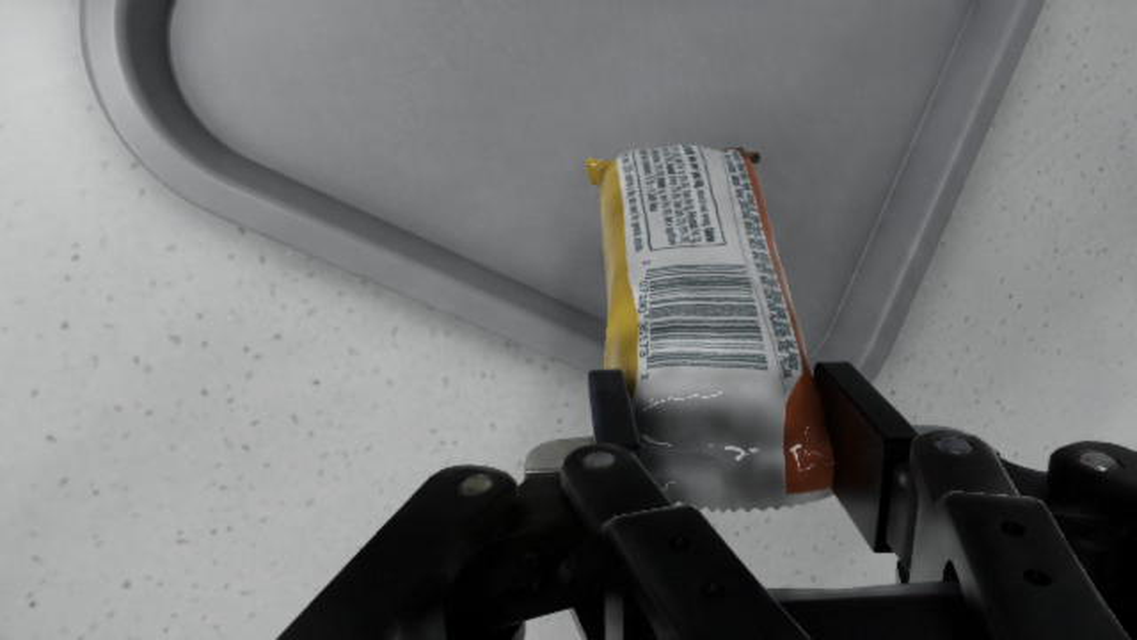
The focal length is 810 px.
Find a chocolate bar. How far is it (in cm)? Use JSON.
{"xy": [679, 232], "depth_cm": 19.2}
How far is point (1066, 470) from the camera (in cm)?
11.7
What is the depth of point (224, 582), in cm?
27.8
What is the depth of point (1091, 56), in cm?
36.4
